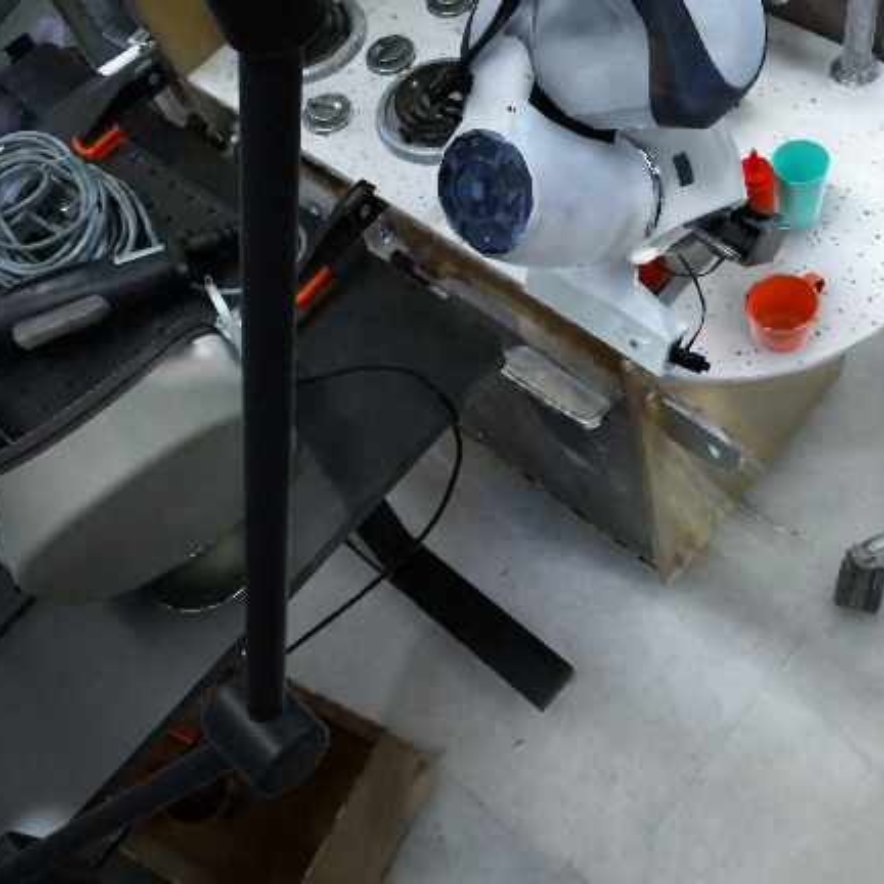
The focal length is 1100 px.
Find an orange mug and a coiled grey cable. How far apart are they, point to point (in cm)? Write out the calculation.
Orange mug: at (788, 310), depth ≈ 92.0 cm
Coiled grey cable: at (89, 187), depth ≈ 87.3 cm
Offset in the image plane ≈ 57.5 cm
Depth offset = 92.0 − 87.3 = 4.7 cm
Distance = √(offset in the image plane² + depth offset²) = √(57.5² + 4.7²) = 57.7 cm
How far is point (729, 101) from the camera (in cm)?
61.2
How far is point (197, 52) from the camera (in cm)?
118.0
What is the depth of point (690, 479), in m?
1.234
